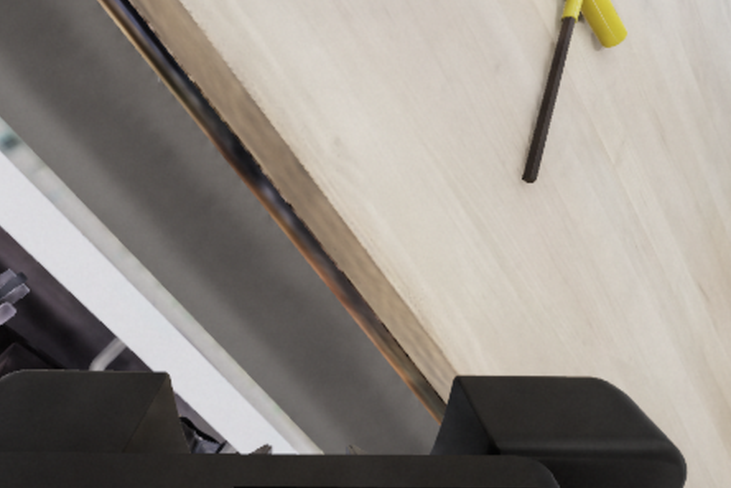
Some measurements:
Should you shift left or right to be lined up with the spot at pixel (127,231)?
left
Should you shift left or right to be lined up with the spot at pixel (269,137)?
left
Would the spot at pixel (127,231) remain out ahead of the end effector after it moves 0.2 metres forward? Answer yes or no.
no
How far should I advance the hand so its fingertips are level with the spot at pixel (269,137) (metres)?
0.070 metres
